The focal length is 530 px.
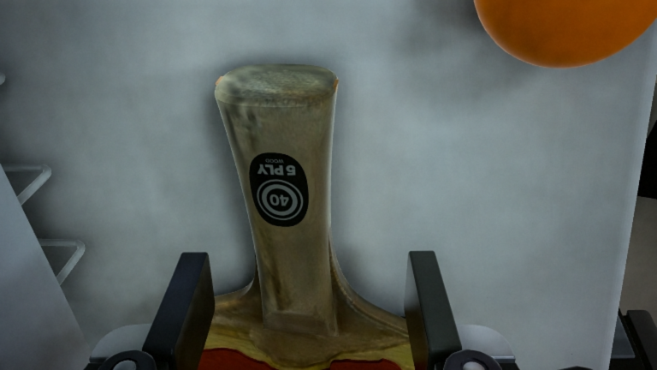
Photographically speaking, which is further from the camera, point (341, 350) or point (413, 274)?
point (341, 350)

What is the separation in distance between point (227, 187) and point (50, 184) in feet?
0.223

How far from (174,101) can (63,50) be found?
3.6 centimetres

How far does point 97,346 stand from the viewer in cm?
11.7

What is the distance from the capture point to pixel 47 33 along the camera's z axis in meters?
0.160

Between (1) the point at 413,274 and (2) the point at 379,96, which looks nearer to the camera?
(1) the point at 413,274

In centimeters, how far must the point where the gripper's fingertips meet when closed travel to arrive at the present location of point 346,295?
3.6

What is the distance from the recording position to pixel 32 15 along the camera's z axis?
0.157 meters

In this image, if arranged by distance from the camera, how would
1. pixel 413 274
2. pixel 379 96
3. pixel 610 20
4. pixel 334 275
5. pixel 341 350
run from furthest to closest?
1. pixel 341 350
2. pixel 334 275
3. pixel 379 96
4. pixel 413 274
5. pixel 610 20

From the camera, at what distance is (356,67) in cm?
15.2

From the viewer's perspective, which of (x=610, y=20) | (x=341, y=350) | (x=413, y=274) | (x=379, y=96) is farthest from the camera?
(x=341, y=350)

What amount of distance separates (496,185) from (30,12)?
0.498 feet

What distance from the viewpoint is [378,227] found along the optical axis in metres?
0.183

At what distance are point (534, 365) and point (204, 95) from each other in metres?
0.164

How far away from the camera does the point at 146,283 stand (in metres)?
0.216

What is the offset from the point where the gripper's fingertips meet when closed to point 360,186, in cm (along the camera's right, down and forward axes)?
(1.6, -2.5, 2.1)

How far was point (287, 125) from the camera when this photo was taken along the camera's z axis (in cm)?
13.7

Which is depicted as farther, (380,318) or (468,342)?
(380,318)

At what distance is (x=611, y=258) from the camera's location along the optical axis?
0.177 m

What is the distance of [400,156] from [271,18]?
57mm

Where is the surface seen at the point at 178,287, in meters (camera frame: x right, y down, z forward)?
(-0.037, 0.025, 0.130)

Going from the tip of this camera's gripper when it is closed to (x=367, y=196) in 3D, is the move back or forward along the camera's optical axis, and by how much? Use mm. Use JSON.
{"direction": "forward", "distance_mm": 23}

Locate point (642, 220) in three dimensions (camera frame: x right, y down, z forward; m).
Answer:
(0.693, 0.078, 1.159)

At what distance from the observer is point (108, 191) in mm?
191

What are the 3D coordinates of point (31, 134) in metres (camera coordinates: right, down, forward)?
(-0.103, -0.017, 0.182)

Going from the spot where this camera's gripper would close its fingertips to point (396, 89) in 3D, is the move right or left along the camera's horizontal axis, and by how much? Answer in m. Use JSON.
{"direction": "right", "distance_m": 0.026}

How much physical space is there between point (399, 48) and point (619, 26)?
0.060m
